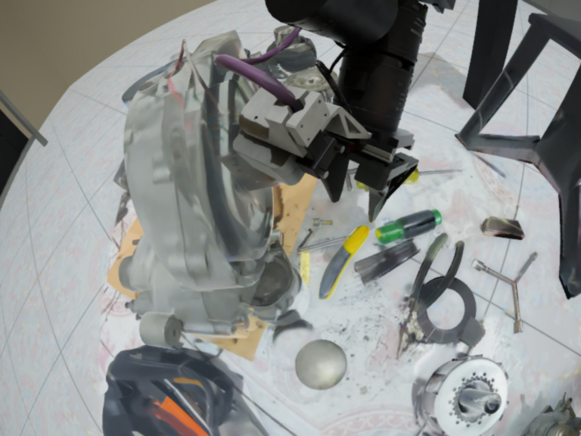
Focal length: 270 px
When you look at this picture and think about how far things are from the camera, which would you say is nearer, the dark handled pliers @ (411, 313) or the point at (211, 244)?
The point at (211, 244).

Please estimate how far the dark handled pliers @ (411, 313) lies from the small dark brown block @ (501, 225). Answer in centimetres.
19.9 centimetres.

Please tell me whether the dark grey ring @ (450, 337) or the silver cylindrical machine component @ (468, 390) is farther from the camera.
The dark grey ring.

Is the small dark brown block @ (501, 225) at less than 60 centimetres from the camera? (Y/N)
Y.

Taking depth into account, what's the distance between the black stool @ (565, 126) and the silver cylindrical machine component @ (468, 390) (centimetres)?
35.2 centimetres.

